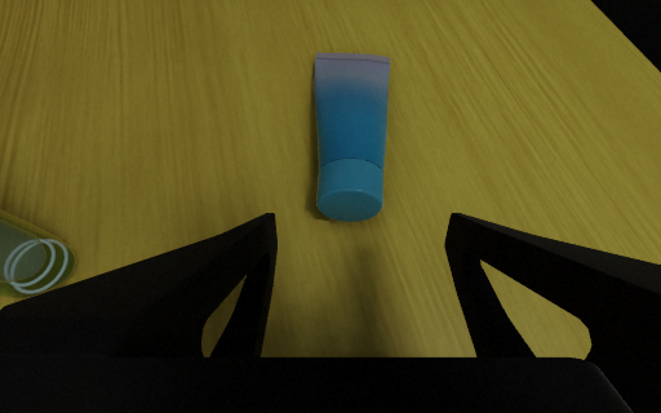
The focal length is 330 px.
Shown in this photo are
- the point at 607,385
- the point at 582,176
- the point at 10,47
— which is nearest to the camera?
the point at 607,385

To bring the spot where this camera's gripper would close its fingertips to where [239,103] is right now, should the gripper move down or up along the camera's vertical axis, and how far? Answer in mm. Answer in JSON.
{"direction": "up", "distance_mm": 78}

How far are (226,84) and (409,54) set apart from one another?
0.14 meters

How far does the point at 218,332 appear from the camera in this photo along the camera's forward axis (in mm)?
161

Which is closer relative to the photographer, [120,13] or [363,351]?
[363,351]

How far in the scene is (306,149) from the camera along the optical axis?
20.7 cm

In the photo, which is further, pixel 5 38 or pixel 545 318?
pixel 5 38

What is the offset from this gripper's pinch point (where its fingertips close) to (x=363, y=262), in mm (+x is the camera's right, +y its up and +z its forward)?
(7, -23, 62)

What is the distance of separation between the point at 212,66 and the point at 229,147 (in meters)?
0.07

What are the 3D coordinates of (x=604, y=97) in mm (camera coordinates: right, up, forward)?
(192, 76, 227)

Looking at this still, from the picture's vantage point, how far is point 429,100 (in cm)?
22.5

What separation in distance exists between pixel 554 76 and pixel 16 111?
1.232 feet

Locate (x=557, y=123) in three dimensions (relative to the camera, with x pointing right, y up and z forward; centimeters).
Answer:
(15.1, 5.6, 21.7)

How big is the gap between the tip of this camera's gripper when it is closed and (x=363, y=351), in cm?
7.6

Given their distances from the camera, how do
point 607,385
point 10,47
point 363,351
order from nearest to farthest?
point 607,385 < point 363,351 < point 10,47

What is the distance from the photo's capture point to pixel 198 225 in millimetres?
185

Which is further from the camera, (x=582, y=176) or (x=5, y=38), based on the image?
(x=5, y=38)

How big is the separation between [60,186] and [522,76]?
1.031ft

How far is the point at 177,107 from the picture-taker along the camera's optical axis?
8.71 inches

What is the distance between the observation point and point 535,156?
0.21 meters

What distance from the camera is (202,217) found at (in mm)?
187

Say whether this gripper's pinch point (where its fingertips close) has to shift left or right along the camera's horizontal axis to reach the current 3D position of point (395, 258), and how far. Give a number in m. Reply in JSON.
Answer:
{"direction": "right", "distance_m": 0.025}

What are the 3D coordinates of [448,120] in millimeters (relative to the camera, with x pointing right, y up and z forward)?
(79, 57, 218)

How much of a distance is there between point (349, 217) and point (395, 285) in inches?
1.71

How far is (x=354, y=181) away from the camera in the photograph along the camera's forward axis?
0.16 m

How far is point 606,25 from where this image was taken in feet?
0.85

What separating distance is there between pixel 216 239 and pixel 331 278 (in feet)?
0.35
